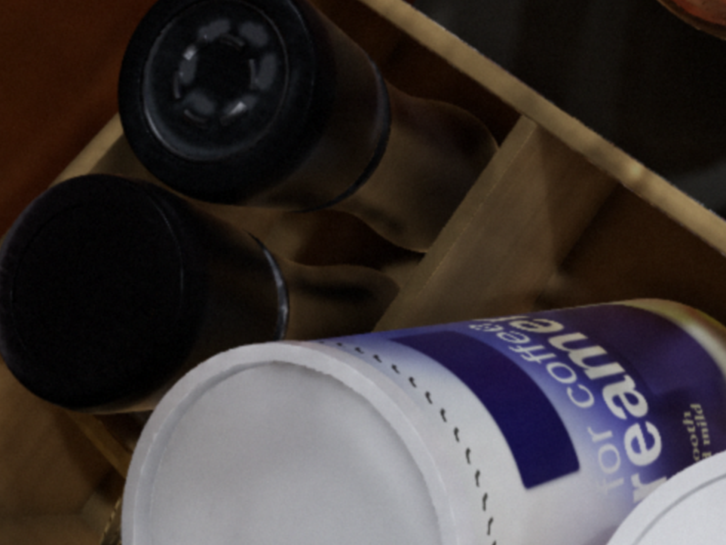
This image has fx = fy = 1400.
[INFO] range to the surface at (36, 389): 336 millimeters
[INFO] distance the surface at (636, 403) to the surface at (697, 257): 115 millimeters
[INFO] the surface at (697, 257) distance from viewpoint: 418 millimeters
[INFO] shallower of the surface at (181, 398) and the surface at (515, 34): the surface at (181, 398)
[INFO] depth of the surface at (346, 162): 349 millimeters
[INFO] camera-to-surface at (437, 294) distance: 383 millimeters
